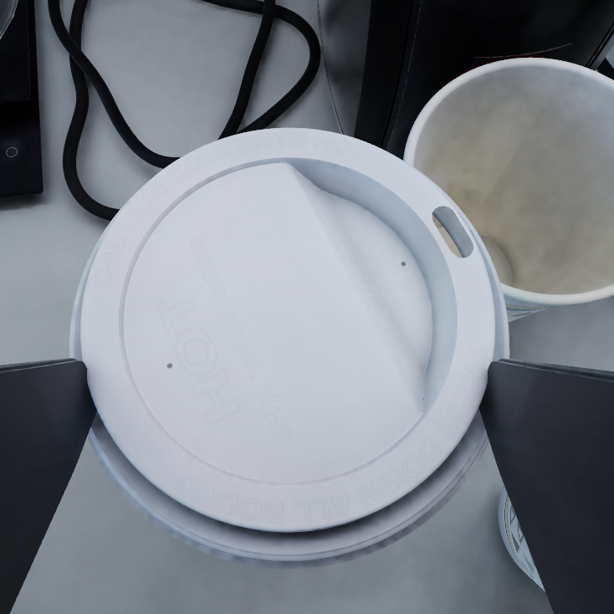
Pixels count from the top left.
What's the as-the-crow-flies distance from the point at [171, 185] to the white cup lid at [320, 333]?

4.0 cm.

What's the as-the-crow-flies distance from the point at [475, 289] to the point at [580, 125]?

13.7 cm.

What's the as-the-crow-flies distance from the point at [129, 301] to the point at [390, 326]?

4.9 cm.

